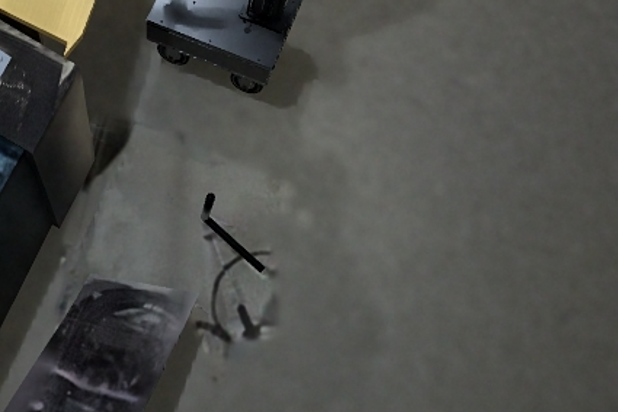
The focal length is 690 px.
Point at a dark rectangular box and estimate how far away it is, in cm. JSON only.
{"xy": [54, 140], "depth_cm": 228.4}
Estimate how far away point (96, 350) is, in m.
2.391
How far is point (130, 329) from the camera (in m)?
2.445
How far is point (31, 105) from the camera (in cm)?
217.8
